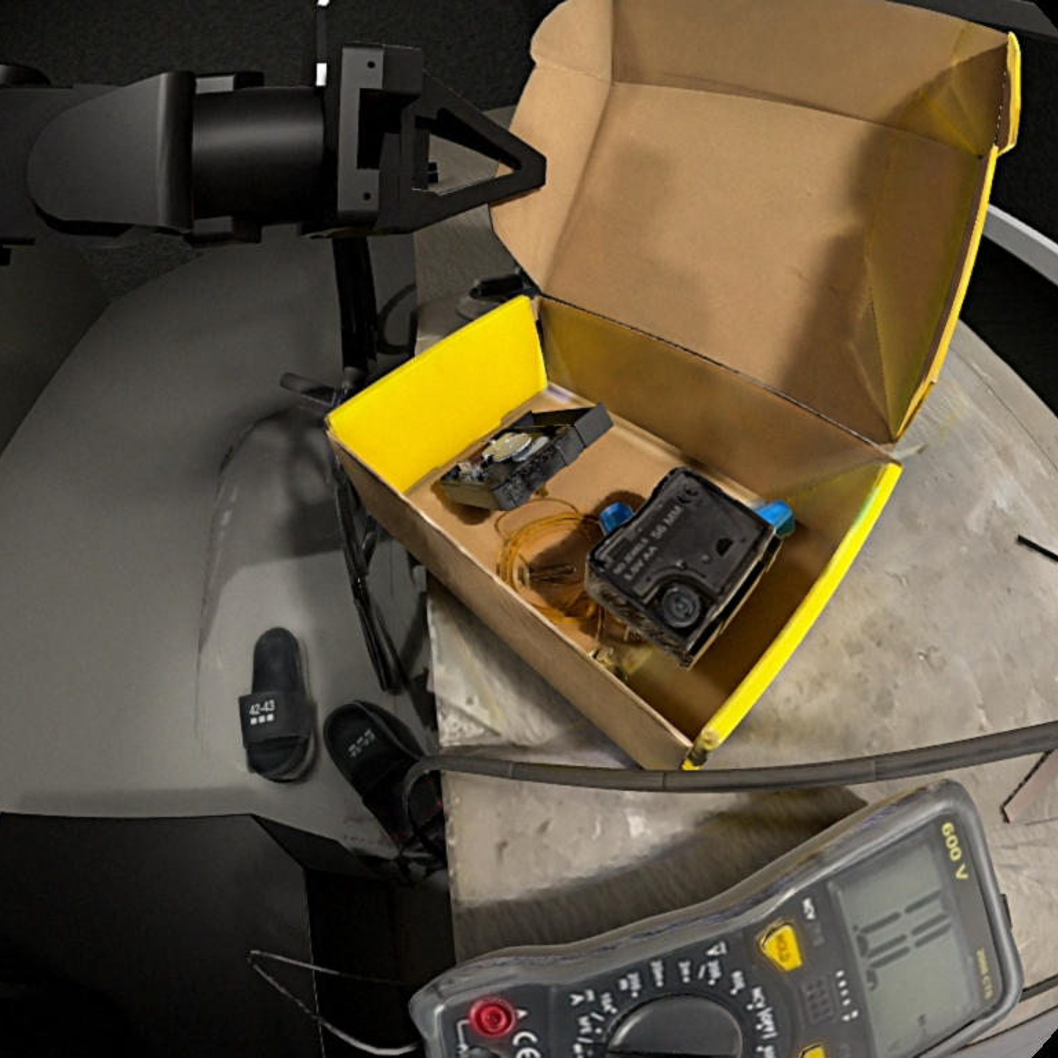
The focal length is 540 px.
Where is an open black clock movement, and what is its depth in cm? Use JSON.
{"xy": [470, 486], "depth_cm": 20.6}
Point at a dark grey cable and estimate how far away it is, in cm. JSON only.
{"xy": [992, 747], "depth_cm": 5.9}
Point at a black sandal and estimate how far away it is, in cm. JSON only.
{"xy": [287, 711], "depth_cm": 75.1}
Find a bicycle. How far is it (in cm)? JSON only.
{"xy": [353, 261], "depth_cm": 60.2}
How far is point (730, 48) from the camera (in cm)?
13.5
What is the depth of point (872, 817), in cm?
8.8
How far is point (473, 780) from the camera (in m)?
0.16
